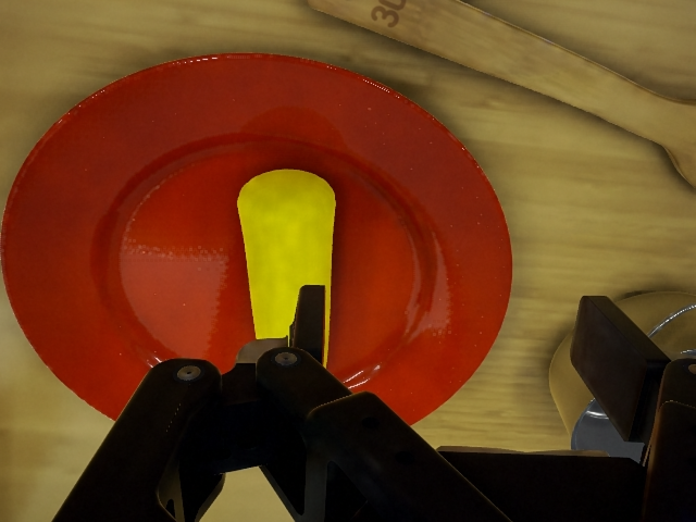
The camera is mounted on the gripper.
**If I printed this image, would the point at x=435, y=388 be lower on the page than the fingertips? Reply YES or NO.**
YES

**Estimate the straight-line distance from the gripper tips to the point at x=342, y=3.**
0.137 m

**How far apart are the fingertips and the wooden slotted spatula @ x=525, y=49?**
0.137 m

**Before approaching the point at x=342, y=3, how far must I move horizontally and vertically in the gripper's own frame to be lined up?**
left 0.030 m, up 0.085 m

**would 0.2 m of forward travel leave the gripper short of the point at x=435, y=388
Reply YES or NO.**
NO

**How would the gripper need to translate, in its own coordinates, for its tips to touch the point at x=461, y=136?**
right 0.027 m, up 0.027 m, forward 0.128 m

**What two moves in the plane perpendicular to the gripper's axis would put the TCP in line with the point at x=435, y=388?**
right 0.025 m, down 0.125 m

